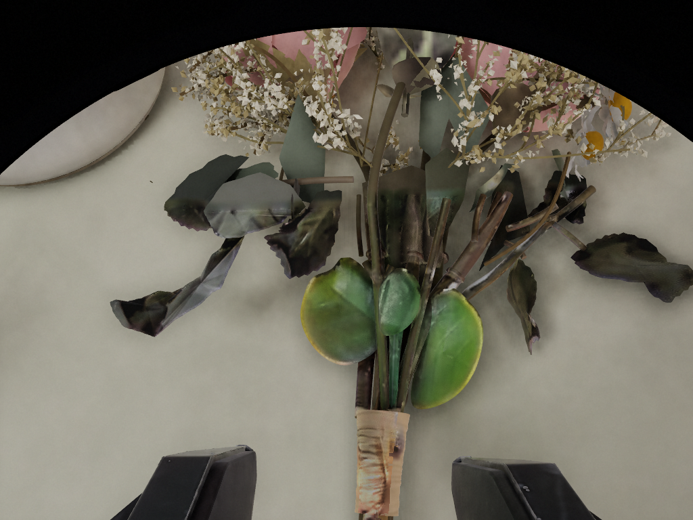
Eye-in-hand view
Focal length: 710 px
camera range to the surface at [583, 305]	0.187 metres.
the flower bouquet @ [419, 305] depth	0.157 metres.
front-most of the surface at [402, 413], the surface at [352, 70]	The surface at [402, 413].
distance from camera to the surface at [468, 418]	0.176 metres.
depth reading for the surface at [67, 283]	0.193 metres.
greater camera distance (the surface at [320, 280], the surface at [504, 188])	The surface at [504, 188].
